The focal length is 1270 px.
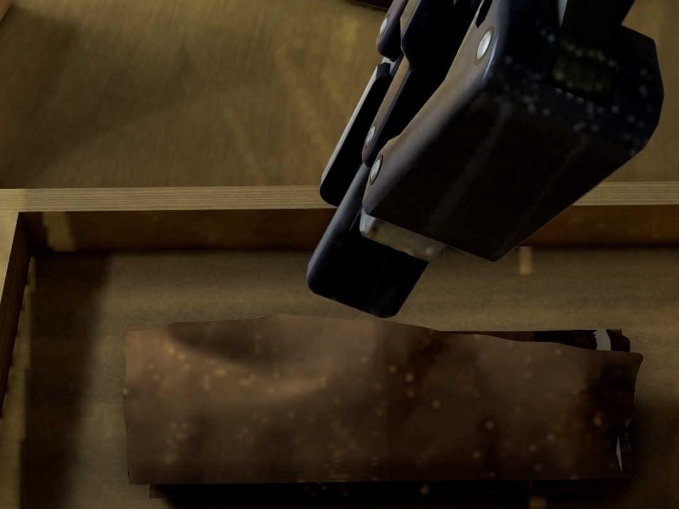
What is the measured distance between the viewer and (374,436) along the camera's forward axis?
290 mm

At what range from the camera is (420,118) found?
0.679 ft

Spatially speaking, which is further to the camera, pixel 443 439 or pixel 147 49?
pixel 147 49

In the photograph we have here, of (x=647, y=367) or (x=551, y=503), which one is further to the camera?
(x=647, y=367)

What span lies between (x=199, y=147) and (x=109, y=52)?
5.3cm

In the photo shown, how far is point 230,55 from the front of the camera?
407 mm

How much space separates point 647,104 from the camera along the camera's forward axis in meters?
0.182

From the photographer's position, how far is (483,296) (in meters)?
0.336

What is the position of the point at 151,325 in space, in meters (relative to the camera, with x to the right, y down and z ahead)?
(-0.049, 0.019, 0.332)

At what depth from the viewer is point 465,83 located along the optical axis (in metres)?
0.186

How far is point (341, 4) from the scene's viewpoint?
1.384ft

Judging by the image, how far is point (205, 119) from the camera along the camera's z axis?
0.389 metres

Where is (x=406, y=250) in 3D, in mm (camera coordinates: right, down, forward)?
(13, -1, 247)

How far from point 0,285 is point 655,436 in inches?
6.55

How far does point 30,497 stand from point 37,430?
1.8cm
